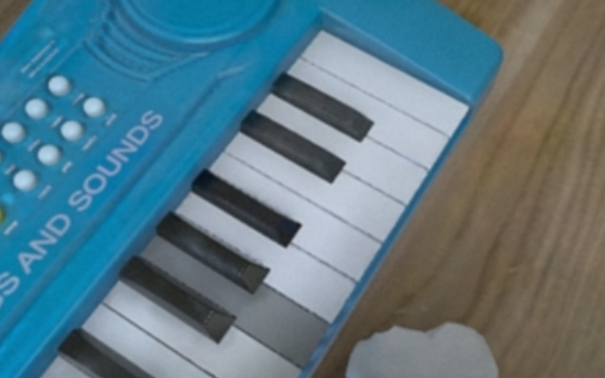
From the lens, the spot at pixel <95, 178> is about 18.9 cm away.
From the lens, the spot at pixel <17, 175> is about 18.7 cm away.
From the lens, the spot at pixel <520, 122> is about 23.8 cm away.
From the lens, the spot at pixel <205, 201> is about 19.5 cm away.
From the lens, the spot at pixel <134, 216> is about 18.3 cm away.
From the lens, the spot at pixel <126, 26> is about 21.6 cm away.
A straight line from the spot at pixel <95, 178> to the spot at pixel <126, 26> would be 6.2 cm long.
